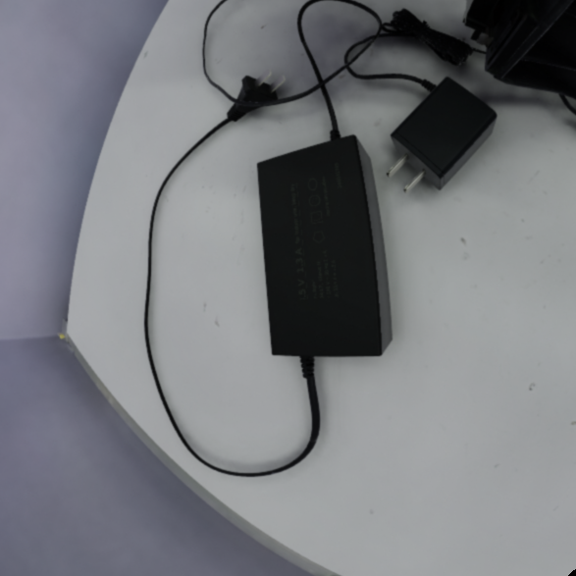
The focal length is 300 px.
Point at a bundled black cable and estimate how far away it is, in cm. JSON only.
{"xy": [450, 47], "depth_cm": 12.9}
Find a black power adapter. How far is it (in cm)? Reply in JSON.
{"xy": [347, 277], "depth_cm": 13.4}
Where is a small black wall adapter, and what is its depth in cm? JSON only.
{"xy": [433, 137], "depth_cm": 12.5}
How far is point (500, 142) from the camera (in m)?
0.127
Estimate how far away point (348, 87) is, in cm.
17.6
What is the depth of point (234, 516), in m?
0.221
